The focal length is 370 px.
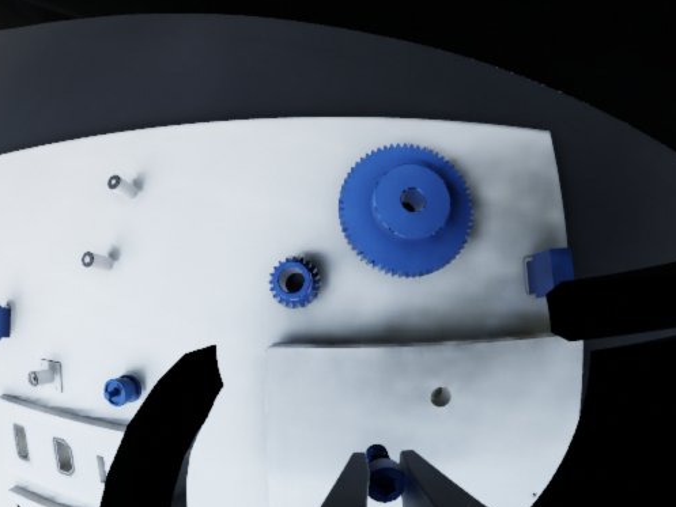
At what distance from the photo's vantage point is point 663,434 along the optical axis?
1.2 centimetres

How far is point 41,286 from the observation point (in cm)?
16.7

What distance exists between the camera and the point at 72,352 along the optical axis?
0.530ft

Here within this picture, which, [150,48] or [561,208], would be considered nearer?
[561,208]

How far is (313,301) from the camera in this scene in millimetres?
167

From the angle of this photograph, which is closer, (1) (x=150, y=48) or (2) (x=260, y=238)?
(2) (x=260, y=238)

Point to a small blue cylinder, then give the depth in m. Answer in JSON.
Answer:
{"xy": [129, 389], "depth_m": 0.149}

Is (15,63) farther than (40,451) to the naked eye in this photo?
Yes

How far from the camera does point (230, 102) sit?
0.190 m

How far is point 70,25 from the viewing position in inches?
8.03

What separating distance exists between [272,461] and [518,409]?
0.368 ft

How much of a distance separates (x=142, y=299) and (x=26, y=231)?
0.326ft

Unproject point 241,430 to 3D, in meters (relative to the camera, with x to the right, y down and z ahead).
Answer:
(-0.045, 0.083, 0.158)

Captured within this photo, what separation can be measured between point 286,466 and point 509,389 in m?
0.104

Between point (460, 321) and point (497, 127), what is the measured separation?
10.5 cm

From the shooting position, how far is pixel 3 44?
20.5 cm

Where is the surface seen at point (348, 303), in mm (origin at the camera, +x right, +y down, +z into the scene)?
(5, 23, 167)

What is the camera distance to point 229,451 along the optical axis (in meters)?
0.156
